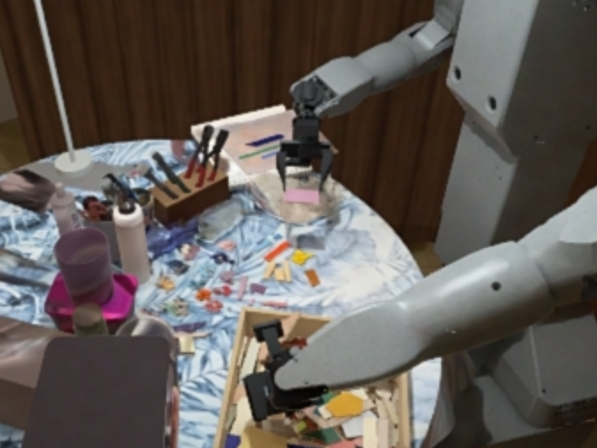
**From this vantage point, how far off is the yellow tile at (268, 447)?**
~1.00 m

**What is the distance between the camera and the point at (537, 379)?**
~1.72 m

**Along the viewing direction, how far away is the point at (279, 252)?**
~1.42 m

